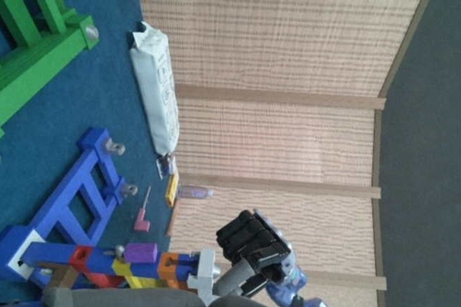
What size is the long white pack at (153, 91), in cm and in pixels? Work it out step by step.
Actual size ~ 35.2 cm
Endpoints: (144, 22), (163, 155)
Apparent size = sqrt((163 - 144)**2 + (155 - 22)**2) = 134 px
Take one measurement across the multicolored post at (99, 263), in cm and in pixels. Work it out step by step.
Actual size ~ 18.1 cm
Endpoints: (19, 257), (195, 271)
Apparent size = sqrt((195 - 19)**2 + (271 - 257)**2) = 177 px
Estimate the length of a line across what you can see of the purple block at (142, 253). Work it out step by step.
Actual size ~ 3.2 cm
Endpoints: (123, 253), (157, 253)
Apparent size = 157 - 123 = 34 px
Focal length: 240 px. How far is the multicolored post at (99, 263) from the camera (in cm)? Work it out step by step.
Depth = focal length * actual size / apparent size = 240 * 18.1 / 177 = 24.5 cm
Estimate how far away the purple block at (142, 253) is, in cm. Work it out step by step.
Depth = focal length * actual size / apparent size = 240 * 3.2 / 34 = 22.6 cm
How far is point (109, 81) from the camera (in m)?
0.457
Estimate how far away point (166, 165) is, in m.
0.823
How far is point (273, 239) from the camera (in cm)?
29.2
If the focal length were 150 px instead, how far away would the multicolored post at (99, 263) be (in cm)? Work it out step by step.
Depth = focal length * actual size / apparent size = 150 * 18.1 / 177 = 15.3 cm
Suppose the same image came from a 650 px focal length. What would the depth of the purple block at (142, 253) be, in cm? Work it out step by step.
Depth = focal length * actual size / apparent size = 650 * 3.2 / 34 = 61.2 cm
